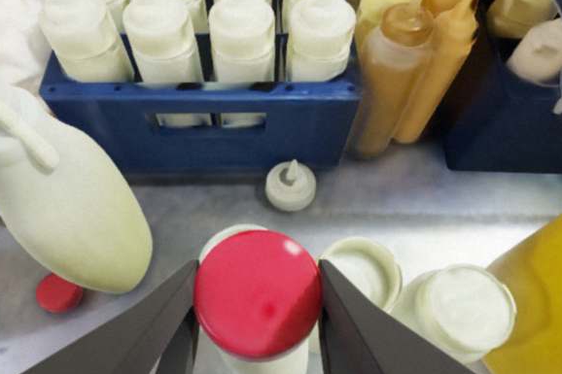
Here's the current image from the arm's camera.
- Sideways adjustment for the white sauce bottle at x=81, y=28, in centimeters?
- 14.5 cm left.
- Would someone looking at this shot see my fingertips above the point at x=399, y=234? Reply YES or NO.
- NO.
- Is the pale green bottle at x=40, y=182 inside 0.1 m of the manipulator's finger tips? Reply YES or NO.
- NO.
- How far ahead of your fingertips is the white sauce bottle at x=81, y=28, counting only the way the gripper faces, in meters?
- 0.237 m.
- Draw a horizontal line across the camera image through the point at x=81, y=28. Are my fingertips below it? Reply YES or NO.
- YES.
